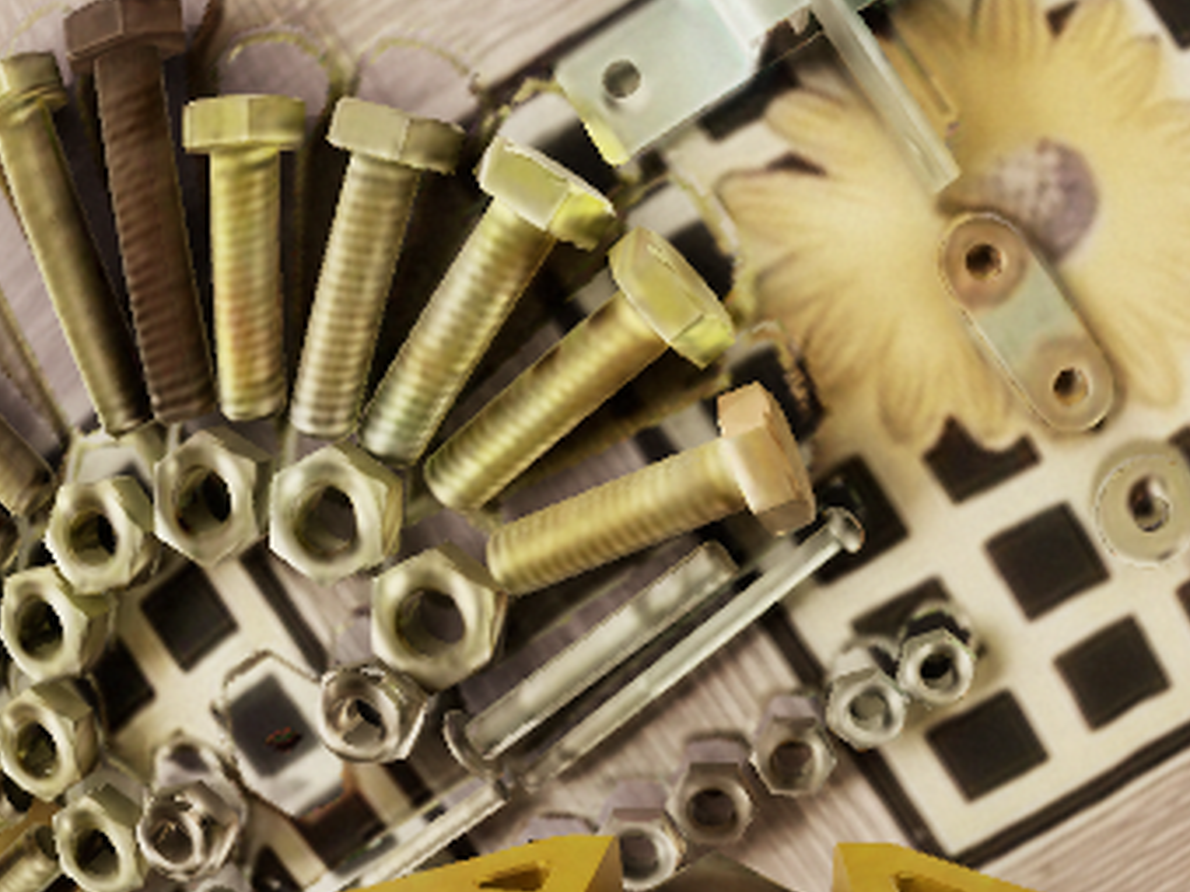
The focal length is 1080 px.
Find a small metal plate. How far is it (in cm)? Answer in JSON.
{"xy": [1013, 316], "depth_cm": 13.8}
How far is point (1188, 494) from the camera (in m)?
0.14
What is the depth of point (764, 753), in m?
0.15
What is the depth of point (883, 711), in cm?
14.9
